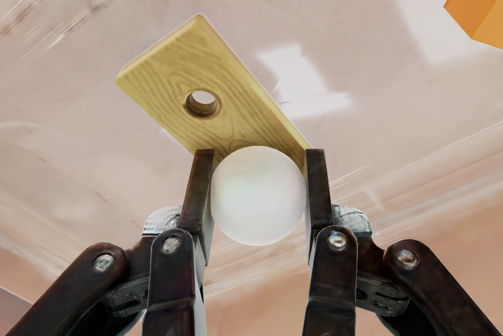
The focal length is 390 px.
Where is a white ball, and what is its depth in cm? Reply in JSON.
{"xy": [245, 199], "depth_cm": 12.7}
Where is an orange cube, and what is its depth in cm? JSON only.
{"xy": [488, 0], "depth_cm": 10.8}
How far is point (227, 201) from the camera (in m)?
0.129
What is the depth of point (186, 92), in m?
0.140
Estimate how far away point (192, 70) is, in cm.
13.5
